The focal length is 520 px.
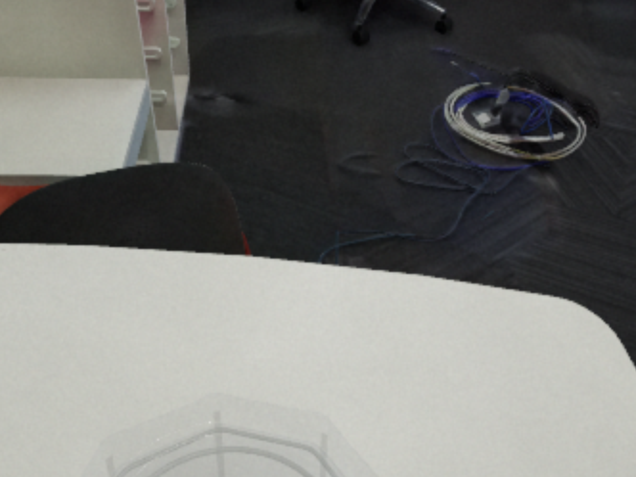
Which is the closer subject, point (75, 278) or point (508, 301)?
point (75, 278)

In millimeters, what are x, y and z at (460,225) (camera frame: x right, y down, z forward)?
(376, -33, 1451)

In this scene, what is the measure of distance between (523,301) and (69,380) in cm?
28.0

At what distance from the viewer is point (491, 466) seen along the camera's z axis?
0.885ft

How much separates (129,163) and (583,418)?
0.856 m

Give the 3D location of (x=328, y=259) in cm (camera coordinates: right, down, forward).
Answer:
(2.1, 5.5, 131.9)

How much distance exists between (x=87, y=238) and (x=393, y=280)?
1.809 ft

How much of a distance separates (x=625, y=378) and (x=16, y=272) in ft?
1.230

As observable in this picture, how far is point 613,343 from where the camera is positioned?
0.331m

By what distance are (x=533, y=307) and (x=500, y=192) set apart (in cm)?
128.6

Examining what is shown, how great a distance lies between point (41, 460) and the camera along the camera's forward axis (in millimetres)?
244

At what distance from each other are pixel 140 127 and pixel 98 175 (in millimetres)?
248

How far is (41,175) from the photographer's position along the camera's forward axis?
861mm

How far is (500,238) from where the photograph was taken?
56.27 inches

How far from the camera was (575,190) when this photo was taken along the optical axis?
1596 mm

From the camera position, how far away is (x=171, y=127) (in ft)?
5.179

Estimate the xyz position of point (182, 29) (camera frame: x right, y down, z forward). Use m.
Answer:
(-0.450, -0.683, 1.708)

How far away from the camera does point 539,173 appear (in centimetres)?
163.8

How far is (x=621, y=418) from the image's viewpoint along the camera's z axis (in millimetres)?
297
